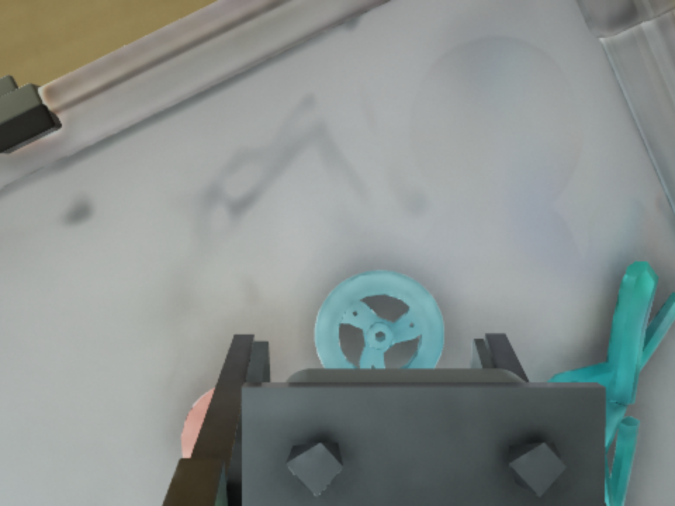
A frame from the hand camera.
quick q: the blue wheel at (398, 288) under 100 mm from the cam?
No

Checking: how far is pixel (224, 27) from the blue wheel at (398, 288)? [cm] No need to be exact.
Roughly 7 cm

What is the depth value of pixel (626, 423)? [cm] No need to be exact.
Roughly 18 cm

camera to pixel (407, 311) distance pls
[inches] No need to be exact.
Roughly 7 in

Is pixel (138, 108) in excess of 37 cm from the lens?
No

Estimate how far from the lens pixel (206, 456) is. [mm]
Roughly 122 mm

